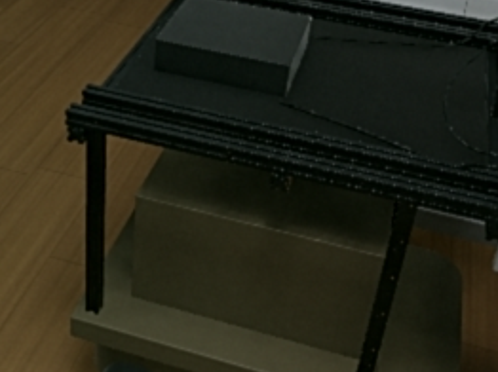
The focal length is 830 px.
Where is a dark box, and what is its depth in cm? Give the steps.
Pixel: (270, 69)
Opposite edges: (163, 30), (301, 57)
Span in the image = √((301 - 163)² + (57 - 30)²) = 141 px
Real span ≈ 27.2 cm
Depth = focal length · real span / span in the image = 830 · 27.2 / 141 = 160.1 cm
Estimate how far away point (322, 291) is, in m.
1.632
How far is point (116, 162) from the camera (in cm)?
266.5
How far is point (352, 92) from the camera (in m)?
1.573
